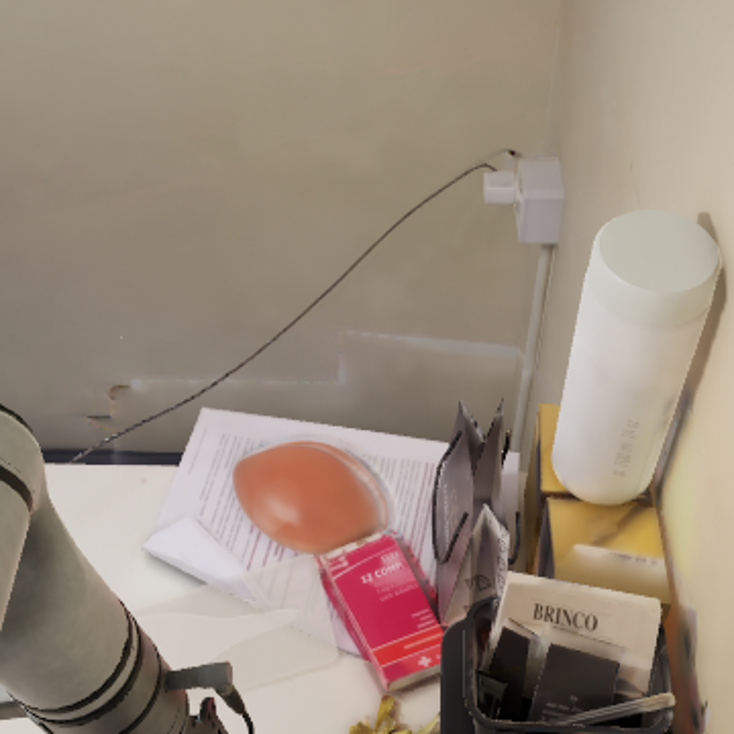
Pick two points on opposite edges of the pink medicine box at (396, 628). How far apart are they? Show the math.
Physical span ≈ 12.7 cm
Edges: (350, 543), (423, 678)
Span in pixels = √((423 - 350)² + (678 - 543)²) = 153 px
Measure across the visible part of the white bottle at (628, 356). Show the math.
Physical span ≈ 7.2 cm
Edges: (572, 341), (686, 373)
Span in pixels = √((686 - 572)² + (373 - 341)²) = 118 px
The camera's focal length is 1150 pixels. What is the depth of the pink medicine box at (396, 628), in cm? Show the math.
Depth = focal length · physical span / span in pixels = 1150 · 12.7 / 153 = 95.5 cm
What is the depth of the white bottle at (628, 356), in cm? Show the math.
Depth = focal length · physical span / span in pixels = 1150 · 7.2 / 118 = 70.2 cm
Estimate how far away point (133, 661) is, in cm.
48.0
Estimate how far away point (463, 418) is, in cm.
85.4
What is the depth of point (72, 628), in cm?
43.5
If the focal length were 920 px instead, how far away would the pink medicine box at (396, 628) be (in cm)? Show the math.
Depth = focal length · physical span / span in pixels = 920 · 12.7 / 153 = 76.4 cm
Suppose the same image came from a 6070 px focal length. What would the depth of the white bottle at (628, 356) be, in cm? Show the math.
Depth = focal length · physical span / span in pixels = 6070 · 7.2 / 118 = 370.4 cm
